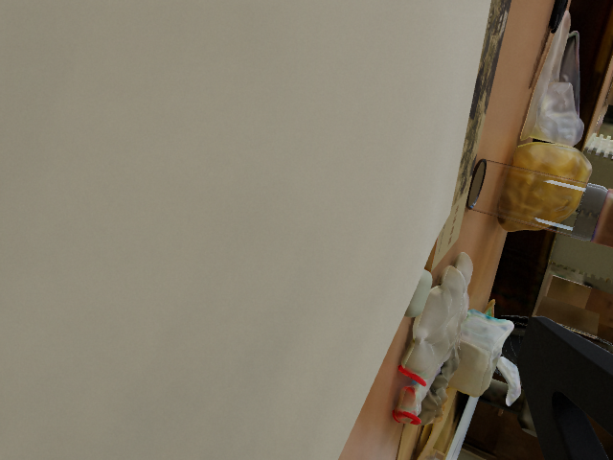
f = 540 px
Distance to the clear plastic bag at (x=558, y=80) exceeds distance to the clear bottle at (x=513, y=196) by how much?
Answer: 0.315 m
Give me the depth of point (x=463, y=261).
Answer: 0.707 m
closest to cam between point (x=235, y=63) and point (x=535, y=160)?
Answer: point (x=235, y=63)
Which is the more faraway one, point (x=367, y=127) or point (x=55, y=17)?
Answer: point (x=367, y=127)
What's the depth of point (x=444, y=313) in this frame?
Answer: 0.617 m
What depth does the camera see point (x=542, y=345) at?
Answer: 0.104 m
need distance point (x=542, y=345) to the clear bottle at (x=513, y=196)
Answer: 0.582 m
